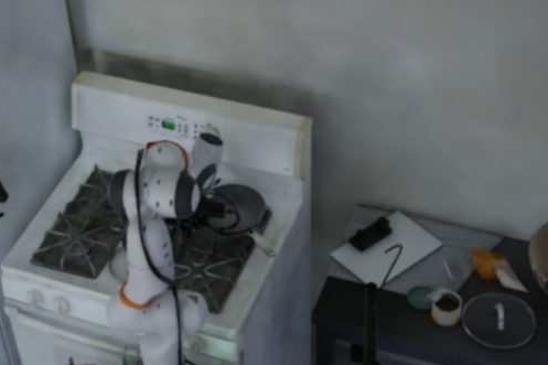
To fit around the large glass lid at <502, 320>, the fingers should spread 0.21 metres.
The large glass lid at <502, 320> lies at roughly 3.34 metres from the camera.
